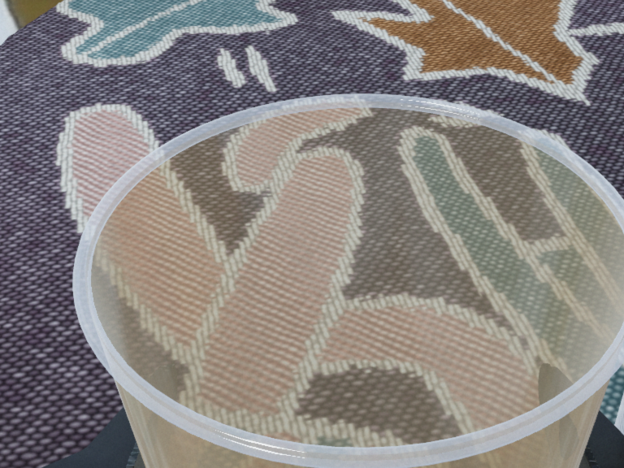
### Compare the depth of pixel (28, 225) and pixel (318, 25); which is closer to the camera?
Comparing how far pixel (28, 225) and pixel (318, 25) are from the camera, the nearer is pixel (28, 225).

### Which of pixel (122, 453) or pixel (346, 34) is the shorter distance from the camera?
Of pixel (122, 453) and pixel (346, 34), the one in front from the camera's view is pixel (122, 453).

### Is pixel (439, 2) at a shallower depth than pixel (34, 166)?
no

### What distance separates pixel (439, 2) from pixel (318, 25)?
A straight line from pixel (439, 2) to pixel (318, 25) would be 6.3 cm long.

### What is the direct line distance between pixel (582, 50) and pixel (28, 225)?
Pixel (582, 50) and pixel (28, 225) are 25.1 cm apart.

### How far away does pixel (582, 50) sit from the point where this was shot?
Pixel (582, 50) is at a depth of 41.7 cm.

